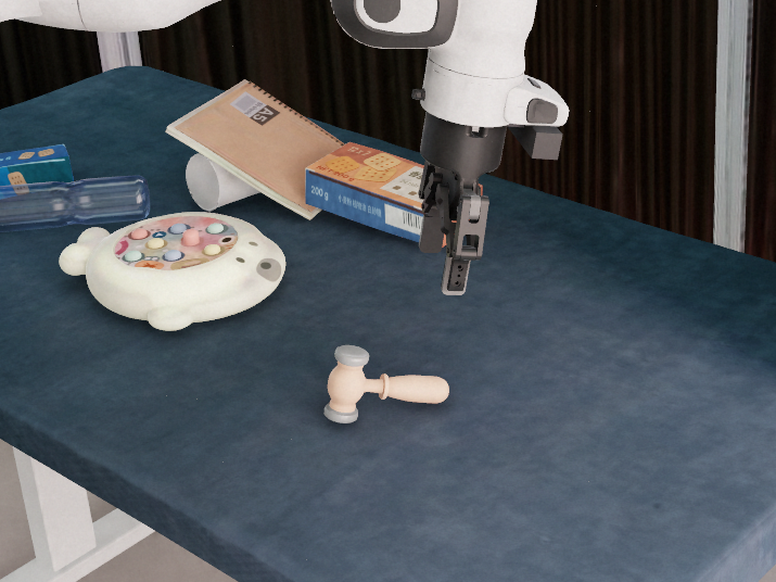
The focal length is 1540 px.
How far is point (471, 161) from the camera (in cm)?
138.1
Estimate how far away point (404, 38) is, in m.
1.32
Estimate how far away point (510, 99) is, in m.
1.36
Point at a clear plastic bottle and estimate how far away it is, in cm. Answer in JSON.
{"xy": [52, 210], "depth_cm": 187.5}
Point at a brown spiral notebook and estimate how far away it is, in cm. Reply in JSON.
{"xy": [254, 142], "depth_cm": 194.3}
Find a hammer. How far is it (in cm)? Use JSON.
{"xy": [347, 383], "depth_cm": 146.4}
